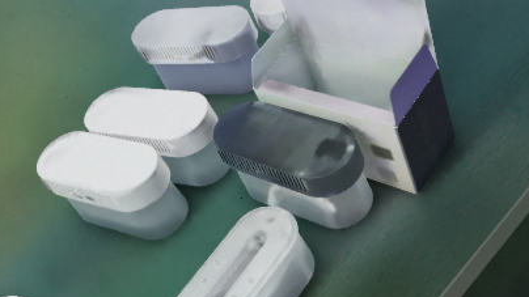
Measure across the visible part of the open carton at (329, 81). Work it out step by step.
True size ≈ 19.7 cm
Edges: (251, 70), (446, 99)
Size in the image = √((446 − 251)² + (99 − 70)²) = 197 px
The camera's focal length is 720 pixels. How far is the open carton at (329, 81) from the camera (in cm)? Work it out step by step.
Distance = focal length × true size / size in the image = 720 × 19.7 / 197 = 72.0 cm
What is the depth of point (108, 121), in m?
0.813
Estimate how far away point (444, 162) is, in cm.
72.8
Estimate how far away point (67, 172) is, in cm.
77.8
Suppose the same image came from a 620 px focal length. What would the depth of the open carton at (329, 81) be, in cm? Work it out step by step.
Distance = focal length × true size / size in the image = 620 × 19.7 / 197 = 62.0 cm
